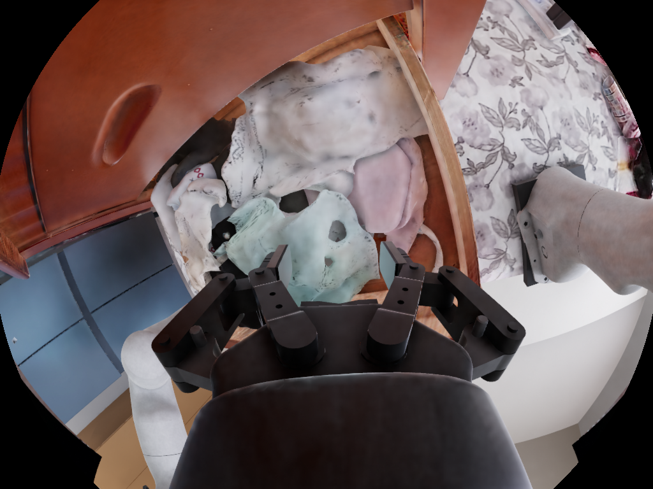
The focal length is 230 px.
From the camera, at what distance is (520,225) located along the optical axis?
0.296m

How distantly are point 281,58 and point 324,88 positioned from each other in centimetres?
5.2

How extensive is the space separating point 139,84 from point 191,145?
0.626ft

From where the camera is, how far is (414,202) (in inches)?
7.70

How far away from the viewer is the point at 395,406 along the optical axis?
23 mm

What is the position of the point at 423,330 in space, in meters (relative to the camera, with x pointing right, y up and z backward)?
(0.033, -0.029, -0.069)

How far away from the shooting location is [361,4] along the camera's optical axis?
0.246 ft

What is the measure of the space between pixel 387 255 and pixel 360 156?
10.8cm

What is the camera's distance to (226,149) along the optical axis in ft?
0.762

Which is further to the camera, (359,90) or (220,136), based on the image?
(220,136)

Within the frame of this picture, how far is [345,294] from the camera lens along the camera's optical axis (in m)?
0.243

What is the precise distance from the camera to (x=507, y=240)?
1.105 feet

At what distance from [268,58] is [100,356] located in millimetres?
1648

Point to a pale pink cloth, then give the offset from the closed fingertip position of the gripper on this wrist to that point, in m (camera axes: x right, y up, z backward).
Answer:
[415, 219], offset (0.083, 0.033, -0.063)

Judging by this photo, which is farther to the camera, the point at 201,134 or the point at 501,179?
the point at 501,179

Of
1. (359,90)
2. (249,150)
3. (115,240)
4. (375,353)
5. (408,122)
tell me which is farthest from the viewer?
(115,240)

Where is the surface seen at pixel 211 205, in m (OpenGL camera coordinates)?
(-0.131, 0.044, -0.237)

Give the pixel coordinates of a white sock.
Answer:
(210,171)

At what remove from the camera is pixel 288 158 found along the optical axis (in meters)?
0.216
